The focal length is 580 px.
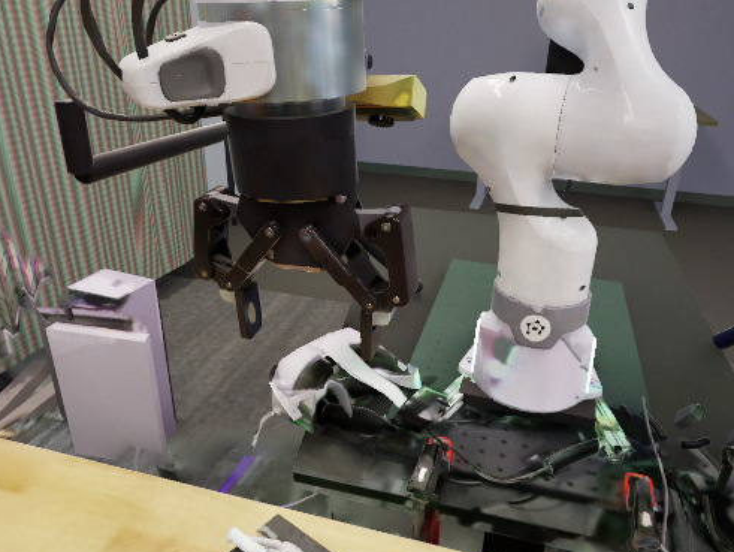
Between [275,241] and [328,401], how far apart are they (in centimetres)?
45.8

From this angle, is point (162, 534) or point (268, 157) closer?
point (268, 157)

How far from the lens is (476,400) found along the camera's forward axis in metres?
0.74

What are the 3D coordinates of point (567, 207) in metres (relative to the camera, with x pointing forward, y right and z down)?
(0.672, 0.232, -0.079)

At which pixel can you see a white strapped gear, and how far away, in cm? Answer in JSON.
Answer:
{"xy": [340, 359], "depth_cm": 73.9}

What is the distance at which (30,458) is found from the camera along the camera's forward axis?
703 mm

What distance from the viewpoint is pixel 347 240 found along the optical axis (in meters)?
0.35

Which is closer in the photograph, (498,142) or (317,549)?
(317,549)

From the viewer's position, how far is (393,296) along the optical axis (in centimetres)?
35.4

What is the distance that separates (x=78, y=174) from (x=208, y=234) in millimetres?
285

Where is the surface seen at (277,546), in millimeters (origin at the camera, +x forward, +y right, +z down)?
(505, -78, 236)

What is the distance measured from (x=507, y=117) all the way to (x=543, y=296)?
0.676 ft

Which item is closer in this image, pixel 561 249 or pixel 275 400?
pixel 561 249

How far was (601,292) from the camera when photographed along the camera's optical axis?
43.29 inches

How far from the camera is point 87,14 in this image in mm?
250

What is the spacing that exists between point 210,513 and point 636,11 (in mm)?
686

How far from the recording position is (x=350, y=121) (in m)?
0.33

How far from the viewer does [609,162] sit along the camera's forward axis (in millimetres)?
589
